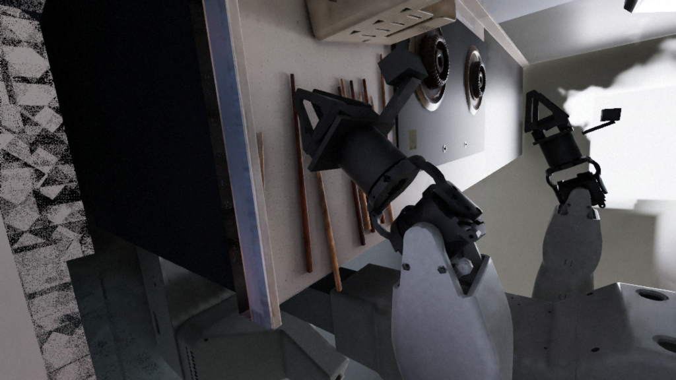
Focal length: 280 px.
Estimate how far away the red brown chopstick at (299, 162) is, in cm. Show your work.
Actual span ≈ 26.2 cm
Edges: (291, 73), (309, 273)
Apparent span = √((309 - 291)² + (273 - 73)²) = 201 px
Distance from the camera = focal length × actual span / apparent span = 280 × 26.2 / 201 = 36.5 cm
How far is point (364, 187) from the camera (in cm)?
28.1
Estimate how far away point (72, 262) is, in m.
0.848
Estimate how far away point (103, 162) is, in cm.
62.1
